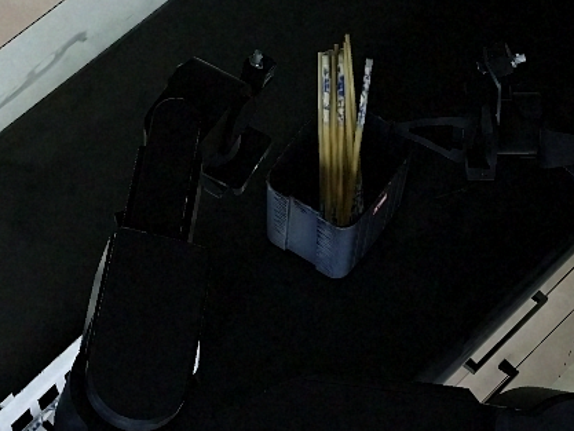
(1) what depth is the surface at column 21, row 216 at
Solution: Looks like 1.72m.
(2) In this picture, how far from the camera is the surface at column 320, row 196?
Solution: 1.68m.
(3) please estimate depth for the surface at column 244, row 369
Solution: It's roughly 1.64m from the lens.
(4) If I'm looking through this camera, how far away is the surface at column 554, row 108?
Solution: 1.63m, roughly.
